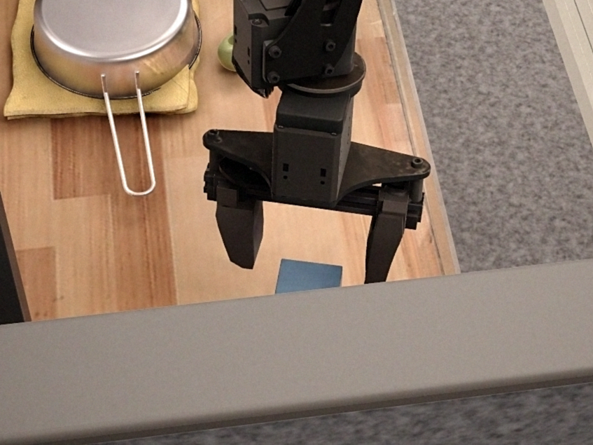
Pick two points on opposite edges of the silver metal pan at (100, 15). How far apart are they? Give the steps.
True size ≈ 8.0 cm
Edge pixels: (84, 96), (197, 16)
Size in the image = √((197 - 84)² + (96 - 16)²) = 138 px
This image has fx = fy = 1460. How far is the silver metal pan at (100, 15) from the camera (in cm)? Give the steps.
Depth = focal length × true size / size in the image = 1460 × 8.0 / 138 = 84.6 cm
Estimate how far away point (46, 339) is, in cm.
46.7
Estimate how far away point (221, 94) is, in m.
0.845
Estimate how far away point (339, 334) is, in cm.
47.3
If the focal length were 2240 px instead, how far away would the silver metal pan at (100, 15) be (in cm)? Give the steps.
Depth = focal length × true size / size in the image = 2240 × 8.0 / 138 = 129.9 cm
